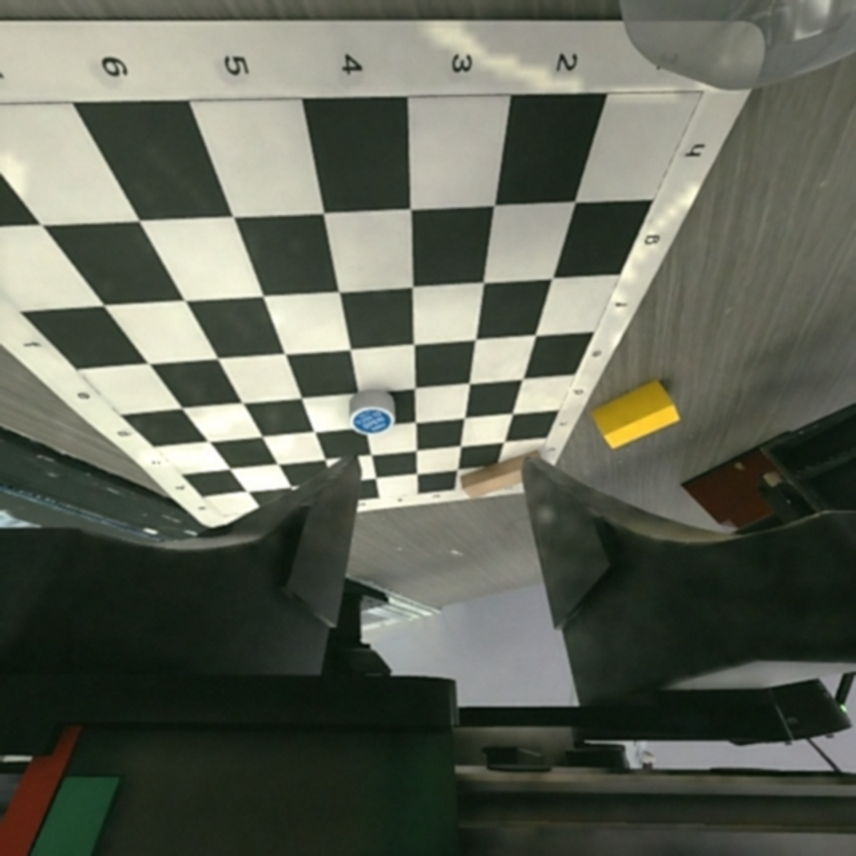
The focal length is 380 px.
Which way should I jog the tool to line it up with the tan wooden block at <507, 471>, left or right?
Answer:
right
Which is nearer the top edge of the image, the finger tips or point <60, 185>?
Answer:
Point <60, 185>.
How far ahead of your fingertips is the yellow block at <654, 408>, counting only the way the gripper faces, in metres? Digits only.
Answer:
0.095
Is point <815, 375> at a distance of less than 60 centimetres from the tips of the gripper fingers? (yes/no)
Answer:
Yes.
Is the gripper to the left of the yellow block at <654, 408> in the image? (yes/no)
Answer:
Yes.
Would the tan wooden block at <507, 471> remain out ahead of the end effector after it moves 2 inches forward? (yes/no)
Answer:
Yes.
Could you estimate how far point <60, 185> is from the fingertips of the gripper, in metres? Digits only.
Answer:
0.173
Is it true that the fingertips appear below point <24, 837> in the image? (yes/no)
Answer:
No.
